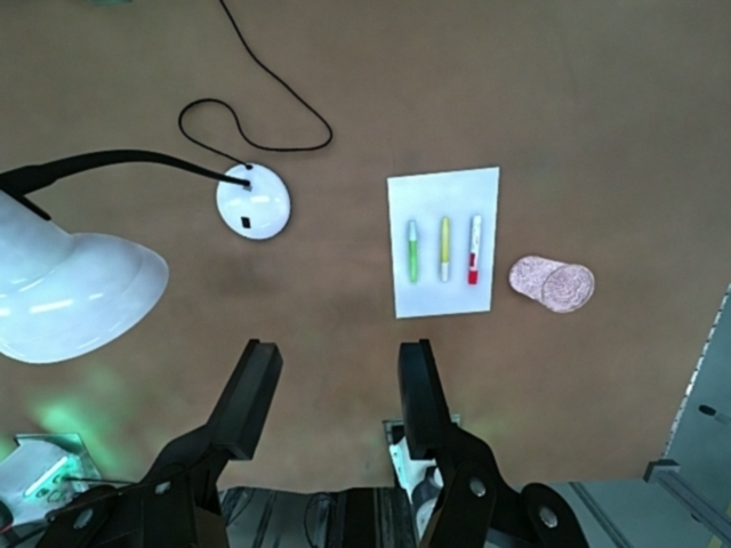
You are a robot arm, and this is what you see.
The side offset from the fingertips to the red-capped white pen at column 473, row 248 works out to 23 cm to the right.
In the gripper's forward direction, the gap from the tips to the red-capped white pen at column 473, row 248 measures 30 cm.
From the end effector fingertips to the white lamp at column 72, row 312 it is 19 cm.
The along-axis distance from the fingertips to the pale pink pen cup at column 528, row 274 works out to 26 cm.
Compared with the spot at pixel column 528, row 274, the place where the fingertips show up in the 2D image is lower.
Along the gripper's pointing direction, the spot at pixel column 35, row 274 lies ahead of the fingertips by 3 cm.
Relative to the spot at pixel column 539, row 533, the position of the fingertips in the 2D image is higher.
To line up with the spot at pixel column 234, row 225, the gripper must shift left.
